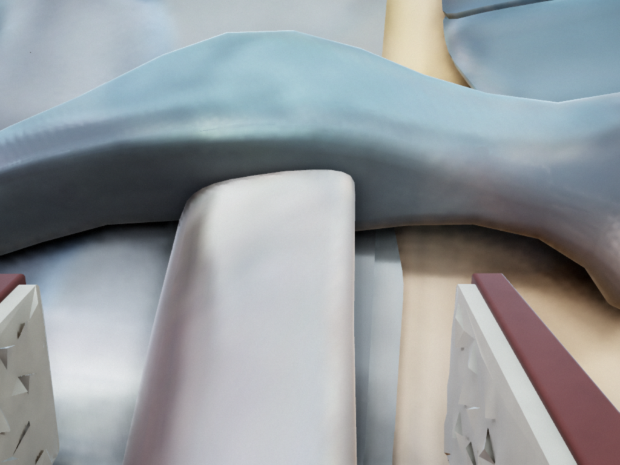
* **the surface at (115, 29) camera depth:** 5.7 inches.
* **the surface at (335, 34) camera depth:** 5.7 inches.
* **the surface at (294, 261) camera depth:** 3.5 inches.
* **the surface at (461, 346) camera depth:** 3.0 inches.
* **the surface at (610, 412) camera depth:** 2.2 inches.
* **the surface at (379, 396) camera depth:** 4.0 inches.
